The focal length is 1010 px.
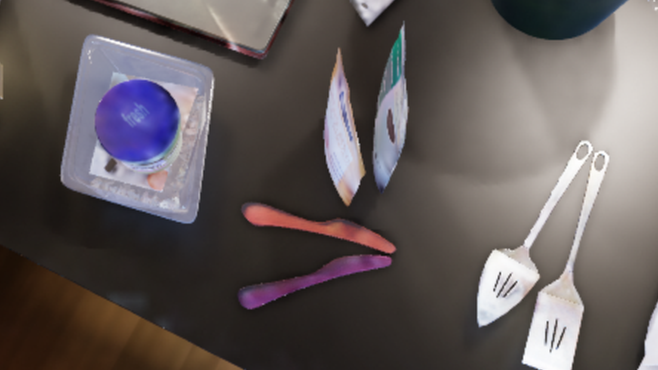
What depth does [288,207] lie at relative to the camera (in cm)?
117.6

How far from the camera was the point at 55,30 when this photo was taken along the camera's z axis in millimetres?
1246

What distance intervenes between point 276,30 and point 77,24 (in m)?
0.247

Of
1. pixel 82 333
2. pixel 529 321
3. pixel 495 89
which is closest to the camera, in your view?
pixel 529 321

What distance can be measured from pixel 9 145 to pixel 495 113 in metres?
0.578

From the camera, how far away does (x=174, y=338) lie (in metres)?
1.888

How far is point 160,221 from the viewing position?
3.845 ft

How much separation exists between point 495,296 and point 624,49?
0.358 m

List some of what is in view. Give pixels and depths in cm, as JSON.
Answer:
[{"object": "purple plastic knife", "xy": [283, 286], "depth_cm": 114.3}, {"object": "green white pouch", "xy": [394, 139], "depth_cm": 106.0}]

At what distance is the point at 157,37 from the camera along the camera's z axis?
124.2cm

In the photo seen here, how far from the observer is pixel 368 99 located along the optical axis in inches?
47.84

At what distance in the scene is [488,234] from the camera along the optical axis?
1.164 metres

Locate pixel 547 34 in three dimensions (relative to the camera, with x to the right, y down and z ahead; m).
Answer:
(0.263, -0.181, 1.215)

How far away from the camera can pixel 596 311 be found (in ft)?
3.728

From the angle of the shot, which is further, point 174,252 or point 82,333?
point 82,333

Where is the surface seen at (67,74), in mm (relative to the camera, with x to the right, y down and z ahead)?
(-317, -134, 1228)

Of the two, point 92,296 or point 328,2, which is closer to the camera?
point 328,2

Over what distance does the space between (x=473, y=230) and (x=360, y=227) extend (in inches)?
5.10
